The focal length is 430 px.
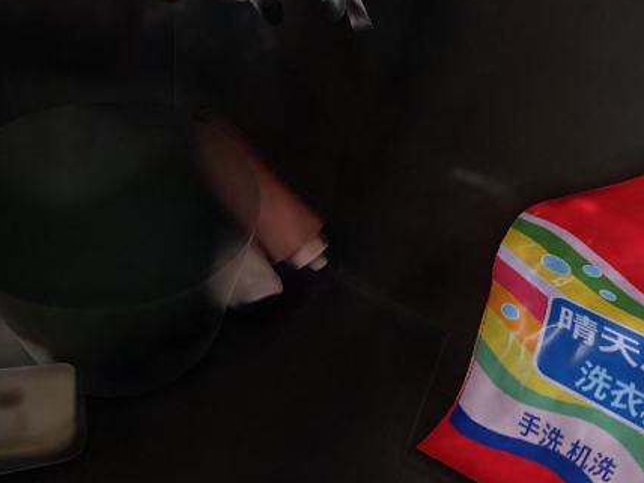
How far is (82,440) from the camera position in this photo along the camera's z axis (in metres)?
0.321

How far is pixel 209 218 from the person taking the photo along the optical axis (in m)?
0.312

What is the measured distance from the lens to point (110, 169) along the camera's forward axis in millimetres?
318

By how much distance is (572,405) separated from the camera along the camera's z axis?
1.151ft

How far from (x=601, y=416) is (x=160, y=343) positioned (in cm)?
34.4

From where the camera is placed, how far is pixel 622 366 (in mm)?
347

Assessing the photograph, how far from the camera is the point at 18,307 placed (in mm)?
257

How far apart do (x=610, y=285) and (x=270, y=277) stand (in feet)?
0.971

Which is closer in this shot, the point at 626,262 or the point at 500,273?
the point at 626,262

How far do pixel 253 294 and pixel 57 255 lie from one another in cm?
20.5

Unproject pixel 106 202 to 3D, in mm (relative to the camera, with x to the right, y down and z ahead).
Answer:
(-153, -28, 296)

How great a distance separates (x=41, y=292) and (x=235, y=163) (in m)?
0.177

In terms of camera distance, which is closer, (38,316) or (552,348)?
(38,316)

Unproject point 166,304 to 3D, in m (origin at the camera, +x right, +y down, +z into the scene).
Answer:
(-0.103, 0.041, 0.278)

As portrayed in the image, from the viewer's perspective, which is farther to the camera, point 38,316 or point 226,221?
point 226,221

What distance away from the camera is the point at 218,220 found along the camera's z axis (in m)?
0.314

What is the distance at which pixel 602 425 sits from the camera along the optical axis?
343 millimetres
